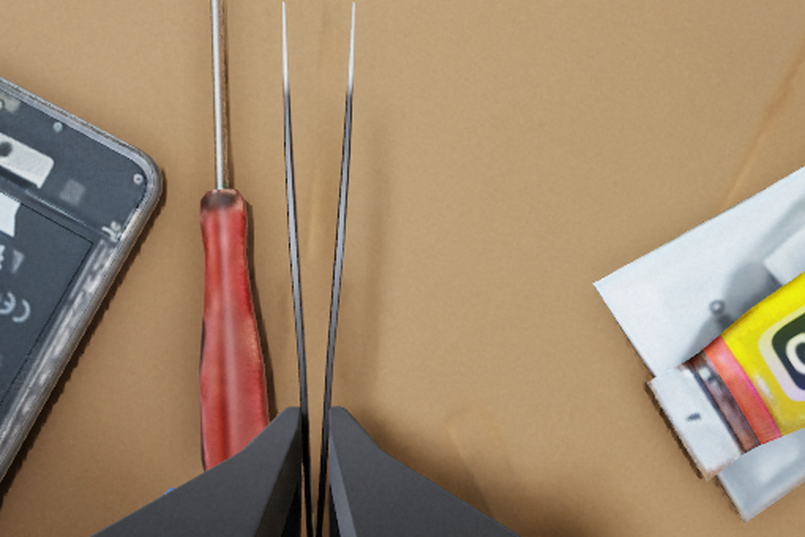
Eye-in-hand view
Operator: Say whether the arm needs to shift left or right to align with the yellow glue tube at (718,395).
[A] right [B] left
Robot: [A]
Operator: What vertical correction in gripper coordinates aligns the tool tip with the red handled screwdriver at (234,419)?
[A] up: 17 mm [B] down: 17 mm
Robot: [B]
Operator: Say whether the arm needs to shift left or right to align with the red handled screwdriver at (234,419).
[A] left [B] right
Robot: [A]
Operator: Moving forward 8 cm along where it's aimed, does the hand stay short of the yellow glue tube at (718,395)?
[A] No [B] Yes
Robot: [A]
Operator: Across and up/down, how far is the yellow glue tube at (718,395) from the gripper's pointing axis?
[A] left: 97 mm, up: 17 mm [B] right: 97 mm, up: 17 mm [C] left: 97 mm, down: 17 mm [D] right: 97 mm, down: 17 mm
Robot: [D]
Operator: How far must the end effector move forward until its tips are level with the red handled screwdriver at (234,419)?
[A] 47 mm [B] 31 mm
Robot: [B]
